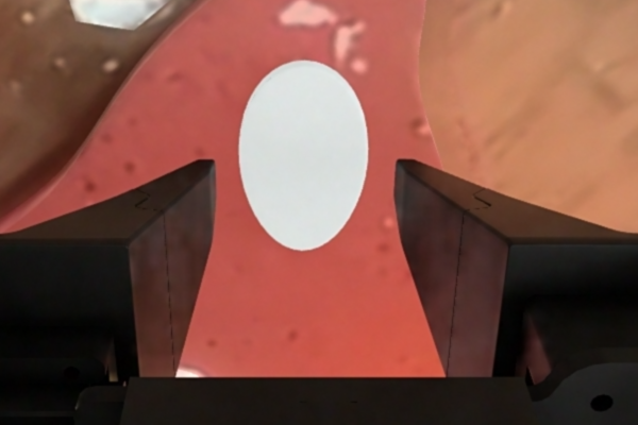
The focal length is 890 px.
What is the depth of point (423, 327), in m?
0.240
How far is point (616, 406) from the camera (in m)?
0.120
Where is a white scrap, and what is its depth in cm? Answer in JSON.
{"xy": [85, 7], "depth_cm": 21.4}
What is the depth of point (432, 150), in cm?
21.7
